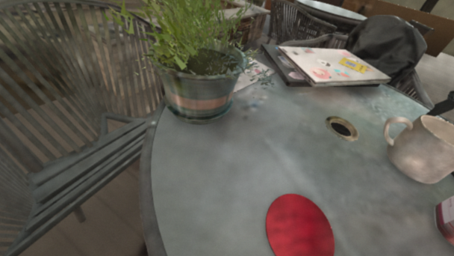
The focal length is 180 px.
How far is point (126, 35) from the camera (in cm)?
59.7
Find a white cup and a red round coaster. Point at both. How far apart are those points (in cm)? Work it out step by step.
White cup: pixel (414, 152), depth ~ 31.8 cm
Red round coaster: pixel (296, 224), depth ~ 23.4 cm
Difference in the image plane ~ 23.7 cm
Depth difference = 31.8 - 23.4 = 8.4 cm
Total distance = sqrt(difference in the image plane**2 + depth difference**2) = sqrt(23.7**2 + 8.4**2) = 25.1 cm
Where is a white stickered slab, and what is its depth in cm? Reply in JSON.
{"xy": [310, 61], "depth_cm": 55.0}
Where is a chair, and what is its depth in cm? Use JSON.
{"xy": [33, 204], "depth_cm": 40.3}
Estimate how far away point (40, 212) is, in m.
0.398
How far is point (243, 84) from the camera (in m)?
0.466
